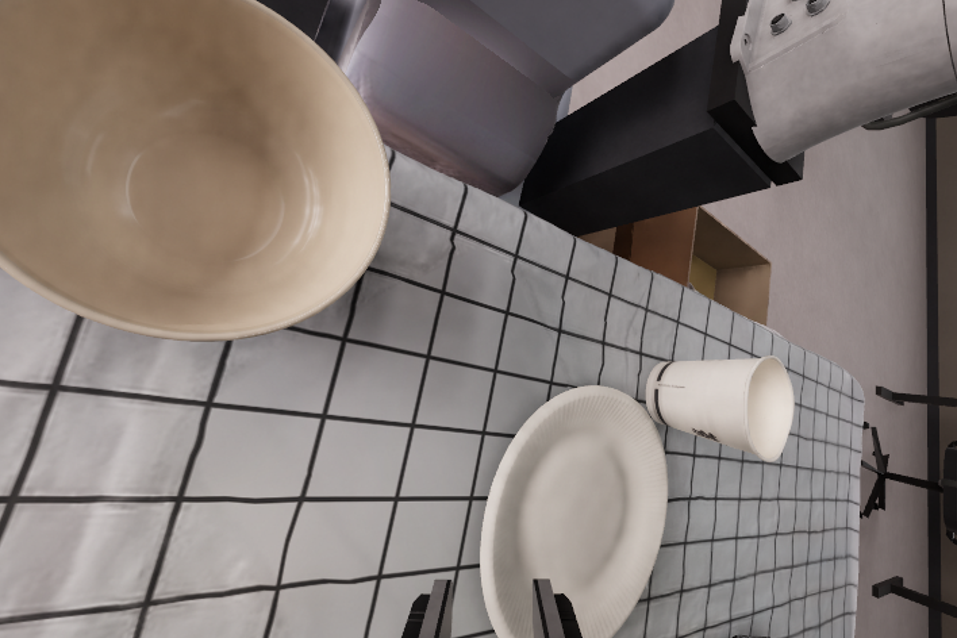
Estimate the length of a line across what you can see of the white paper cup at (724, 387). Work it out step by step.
Real size ≈ 6.2 cm
Opposite edges: (706, 438), (735, 359)
Apparent size = √((735 - 706)² + (438 - 359)²) = 84 px
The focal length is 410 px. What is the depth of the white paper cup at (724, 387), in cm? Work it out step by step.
Depth = focal length · real size / apparent size = 410 · 6.2 / 84 = 30.3 cm
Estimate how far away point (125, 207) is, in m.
0.154
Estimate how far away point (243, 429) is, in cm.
17.9
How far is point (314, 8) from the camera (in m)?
0.397
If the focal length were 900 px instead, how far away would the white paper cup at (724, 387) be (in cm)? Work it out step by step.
Depth = focal length · real size / apparent size = 900 · 6.2 / 84 = 66.4 cm
